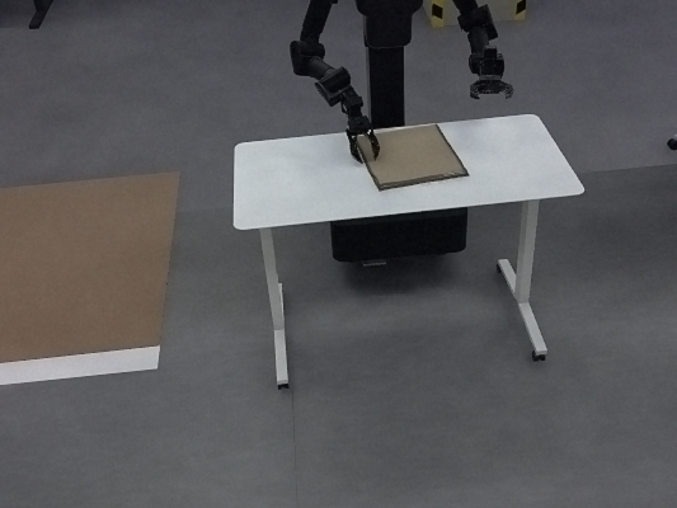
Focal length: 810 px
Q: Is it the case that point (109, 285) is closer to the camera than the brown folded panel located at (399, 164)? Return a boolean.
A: False
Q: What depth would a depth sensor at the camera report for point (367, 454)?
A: 2.90 metres.
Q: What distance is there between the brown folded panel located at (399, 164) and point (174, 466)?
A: 1.36 metres.
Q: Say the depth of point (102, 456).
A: 2.95 metres.
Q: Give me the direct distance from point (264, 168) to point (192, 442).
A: 1.05 metres.
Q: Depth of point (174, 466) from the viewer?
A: 2.90 metres.
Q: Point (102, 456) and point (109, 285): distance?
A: 1.00 metres.
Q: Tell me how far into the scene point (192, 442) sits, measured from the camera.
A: 2.98 metres.
